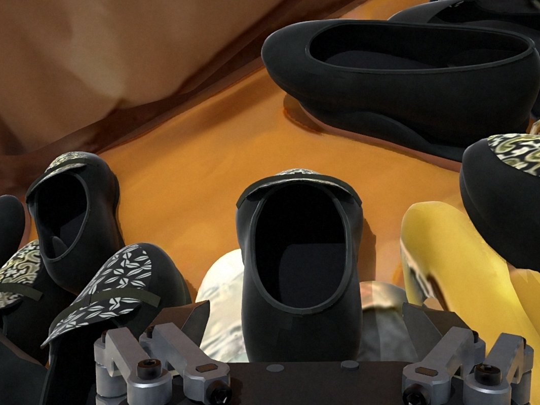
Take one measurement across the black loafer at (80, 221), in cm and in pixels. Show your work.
True size ≈ 7.7 cm
Endpoints: (37, 235), (115, 211)
Size in the image = √((115 − 37)² + (235 − 211)²) = 82 px
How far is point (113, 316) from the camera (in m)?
0.29
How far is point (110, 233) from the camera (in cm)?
45.2
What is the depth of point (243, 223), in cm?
32.0
